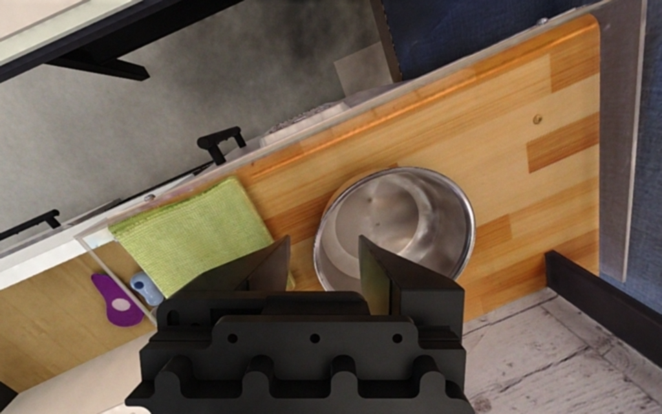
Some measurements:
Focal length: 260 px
Give me the depth of the point at <108, 81>. No need to be exact. Reply in plain English.
Relative to the camera, the point at <108, 81> sits at a depth of 60 centimetres.
How far does the camera sit from the point at <385, 247>? No need to be exact. Reply in plain English.
From the viewpoint of this photo, the point at <385, 247> is 23 centimetres away.
Looking at this photo, what's the depth of the point at <219, 155>? No need to be exact. Reply in plain English.
Along the camera's viewing axis, the point at <219, 155> is 33 centimetres out.
Is the point at <136, 26> less than 63 centimetres away from where the picture was taken? Reply YES or NO.
YES.
Could you estimate how far the point at <445, 368> is from the camera? No need to be exact. Reply in plain English.
The point at <445, 368> appears at a camera distance of 6 centimetres.
How much distance separates the camera from the point at <55, 160>? No need to be exact. Reply in plain English.
Measured from the camera, the point at <55, 160> is 65 centimetres away.
What's the z-distance of the point at <6, 145> from the camera? No need to be exact. Reply in plain English.
The camera depth at the point at <6, 145> is 62 centimetres.
If I drew a straight line from the point at <445, 368> to the point at <108, 81>, how long would it be? No need to be exact. Reply in plain English.
The distance separating the point at <445, 368> and the point at <108, 81> is roughly 83 centimetres.
